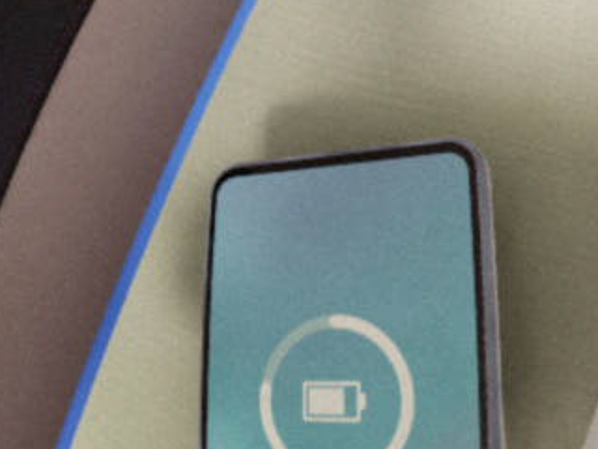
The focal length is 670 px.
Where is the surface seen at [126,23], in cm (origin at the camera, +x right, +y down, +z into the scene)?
(-6.2, -6.9, 22.3)

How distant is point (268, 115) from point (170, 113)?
0.156ft

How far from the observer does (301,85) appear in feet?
0.76

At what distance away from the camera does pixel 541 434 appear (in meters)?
0.17

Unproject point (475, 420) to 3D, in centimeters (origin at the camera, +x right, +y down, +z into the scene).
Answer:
(3.6, 4.2, 13.4)

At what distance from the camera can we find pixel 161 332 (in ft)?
0.75

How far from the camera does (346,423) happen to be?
14.5 cm

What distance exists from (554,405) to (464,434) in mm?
53

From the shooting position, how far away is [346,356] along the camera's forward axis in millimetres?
149

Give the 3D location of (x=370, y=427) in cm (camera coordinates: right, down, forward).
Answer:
(1.5, 4.5, 14.3)

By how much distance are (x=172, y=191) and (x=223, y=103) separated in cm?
3.7

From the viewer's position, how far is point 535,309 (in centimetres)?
18.1

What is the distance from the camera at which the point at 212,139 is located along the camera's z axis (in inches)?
9.49

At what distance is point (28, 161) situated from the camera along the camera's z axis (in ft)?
0.68

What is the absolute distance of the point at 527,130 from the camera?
0.20 meters

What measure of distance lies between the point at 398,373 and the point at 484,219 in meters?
0.04
